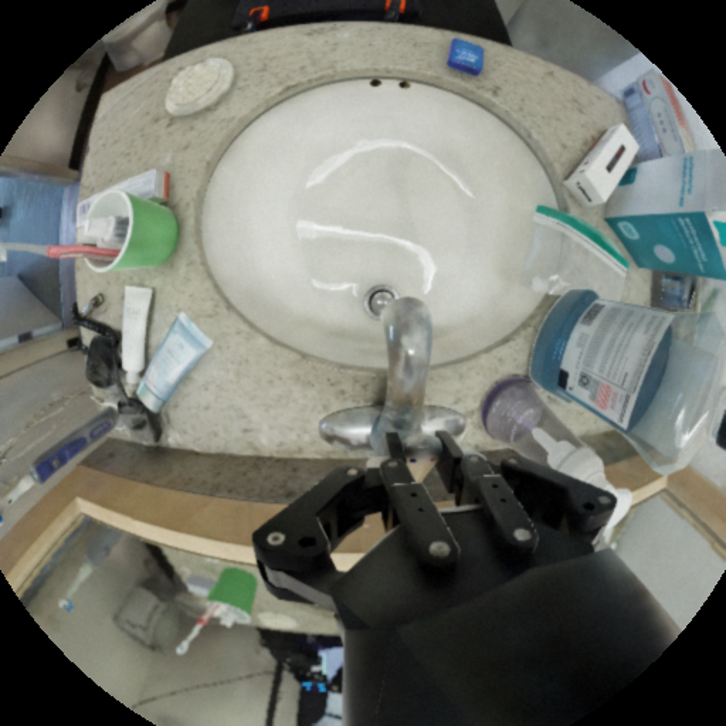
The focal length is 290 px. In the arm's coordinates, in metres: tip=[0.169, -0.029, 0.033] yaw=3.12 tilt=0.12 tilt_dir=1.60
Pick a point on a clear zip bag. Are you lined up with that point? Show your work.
Clear zip bag: at (565, 251)
Going straight down, the gripper lands at: (400, 403)
Gap right in the image: about 0.200 m
Gap up in the image: about 0.145 m
Image right, in the arm's axes = (cos(yaw), sin(yaw)) = (cos(3.12), sin(3.12)) = (-1.000, 0.022)
Image up, in the arm's axes = (-sin(yaw), cos(yaw)) = (-0.022, -1.000)
Move = gap right * image right + gap up * image up = 0.200 * (-1.000, 0.022) + 0.145 * (-0.022, -1.000) = (-0.203, -0.141) m
Goal = tip + move = (0.169, -0.029) + (-0.203, -0.141) = (-0.034, -0.170) m
Distance to move = sqrt((-0.203)^2 + (-0.141)^2) = 0.247 m
Lined up (within 0.02 m)? 0.247 >= 0.02, so no
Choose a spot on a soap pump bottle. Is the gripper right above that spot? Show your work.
Soap pump bottle: at (539, 426)
Going straight down, the gripper lands at: (400, 403)
Gap right in the image: about 0.129 m
Gap up in the image: about -0.021 m
Image right, in the arm's axes = (cos(yaw), sin(yaw)) = (cos(3.12), sin(3.12)) = (-1.000, 0.022)
Image up, in the arm's axes = (-sin(yaw), cos(yaw)) = (-0.022, -1.000)
Move = gap right * image right + gap up * image up = 0.129 * (-1.000, 0.022) + (-0.021) * (-0.022, -1.000) = (-0.129, 0.024) m
Goal = tip + move = (0.169, -0.029) + (-0.129, 0.024) = (0.040, -0.005) m
Distance to move = sqrt((-0.129)^2 + 0.024^2) = 0.131 m
Lined up (within 0.02 m)? 0.131 >= 0.02, so no
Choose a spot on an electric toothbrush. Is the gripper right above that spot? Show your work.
Electric toothbrush: at (102, 423)
Going straight down, the gripper lands at: (400, 403)
Gap right in the image: about -0.347 m
Gap up in the image: about -0.046 m
Image right, in the arm's axes = (cos(yaw), sin(yaw)) = (cos(3.12), sin(3.12)) = (-1.000, 0.022)
Image up, in the arm's axes = (-sin(yaw), cos(yaw)) = (-0.022, -1.000)
Move = gap right * image right + gap up * image up = -0.347 * (-1.000, 0.022) + (-0.046) * (-0.022, -1.000) = (0.348, 0.038) m
Goal = tip + move = (0.169, -0.029) + (0.348, 0.038) = (0.517, 0.009) m
Distance to move = sqrt(0.348^2 + 0.038^2) = 0.350 m
Lined up (within 0.02 m)? 0.350 >= 0.02, so no
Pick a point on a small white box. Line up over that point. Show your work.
Small white box: at (603, 175)
Going straight down, the gripper lands at: (400, 403)
Gap right in the image: about 0.239 m
Gap up in the image: about 0.243 m
Image right, in the arm's axes = (cos(yaw), sin(yaw)) = (cos(3.12), sin(3.12)) = (-1.000, 0.022)
Image up, in the arm's axes = (-sin(yaw), cos(yaw)) = (-0.022, -1.000)
Move = gap right * image right + gap up * image up = 0.239 * (-1.000, 0.022) + 0.243 * (-0.022, -1.000) = (-0.244, -0.238) m
Goal = tip + move = (0.169, -0.029) + (-0.244, -0.238) = (-0.075, -0.267) m
Distance to move = sqrt((-0.244)^2 + (-0.238)^2) = 0.341 m
Lined up to begin with (within 0.02 m)? 0.341 >= 0.02, so no
